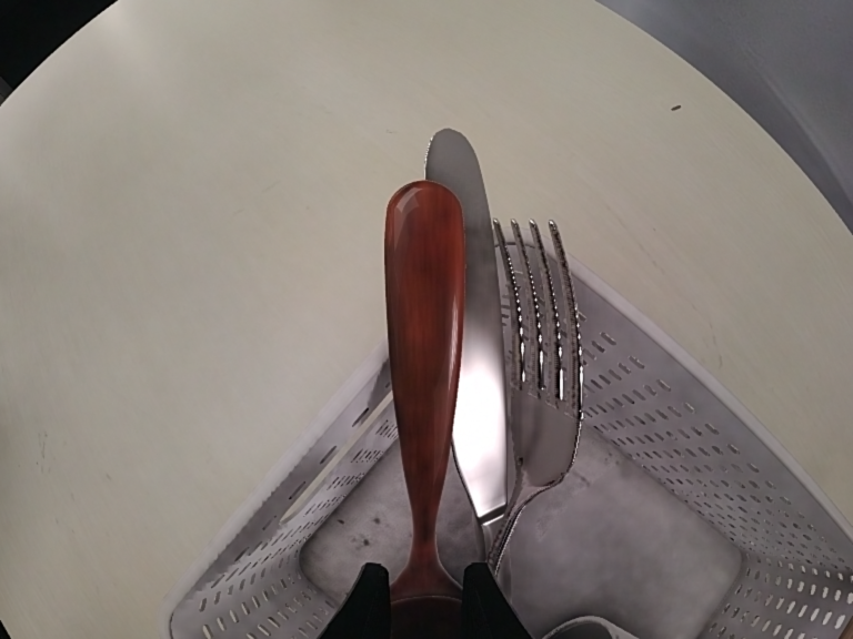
### Homework: given the wrist camera view, must the robot's hand move up or down to point directly at the silver fork at x=537, y=443?
up

### Give the horizontal offset in the image from the fingertips to the silver fork at x=537, y=443.
right by 3cm

### Is the spot at x=832, y=405 positioned to the left or right of the gripper in this frame?
right

